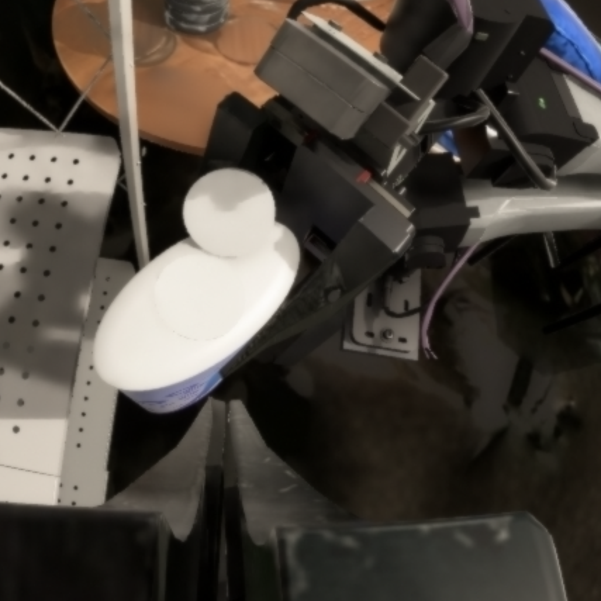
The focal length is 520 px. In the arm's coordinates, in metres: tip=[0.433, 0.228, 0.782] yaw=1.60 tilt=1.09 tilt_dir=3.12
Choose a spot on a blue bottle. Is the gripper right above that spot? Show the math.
Blue bottle: pixel (217, 282)
Spot straight below the gripper: (181, 448)
Gap right in the picture ~ 0.003 m
Gap up in the picture ~ 0.057 m
Picture right, in the arm's axes = (cos(yaw), sin(yaw)) = (cos(1.60), sin(1.60)) = (-0.029, 1.000)
Picture up, in the arm's axes = (-sin(yaw), cos(yaw)) = (-1.000, -0.029)
Move = gap right * picture right + gap up * picture up = 0.003 * (-0.029, 1.000) + 0.057 * (-1.000, -0.029) = (-0.057, 0.001) m
New position = tip + move = (0.433, 0.228) + (-0.057, 0.001) = (0.376, 0.229) m
Length of the move = sqrt((-0.057)**2 + 0.001**2) = 0.057 m
Lined up (within 0.02 m)? 0.057 >= 0.02, so no
